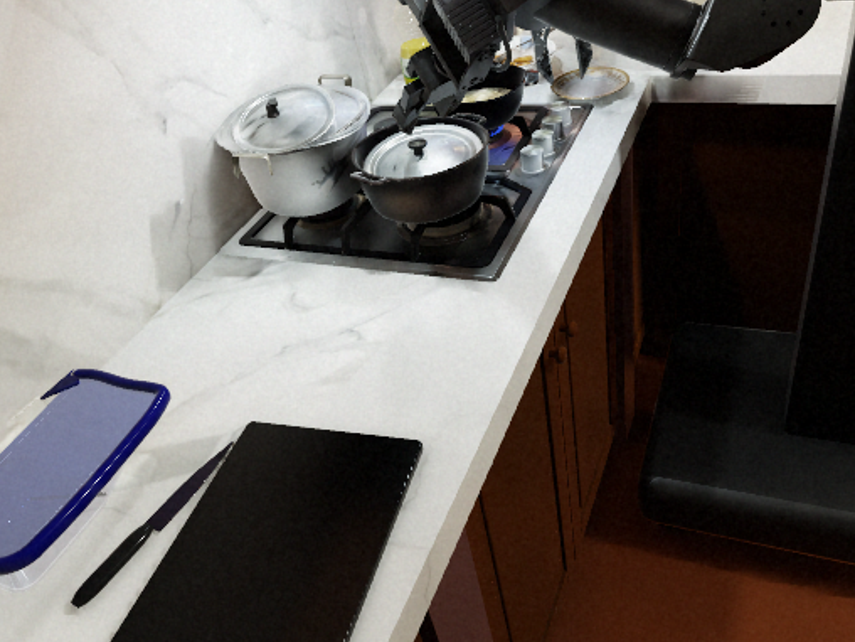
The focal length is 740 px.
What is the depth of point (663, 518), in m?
1.603
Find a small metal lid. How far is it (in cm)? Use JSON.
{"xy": [292, 120], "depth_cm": 113.6}
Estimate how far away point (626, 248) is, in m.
1.596
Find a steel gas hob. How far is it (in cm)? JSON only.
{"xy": [234, 250], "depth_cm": 125.1}
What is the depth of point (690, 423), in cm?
167.2
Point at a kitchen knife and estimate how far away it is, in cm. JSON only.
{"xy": [118, 553], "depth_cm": 78.4}
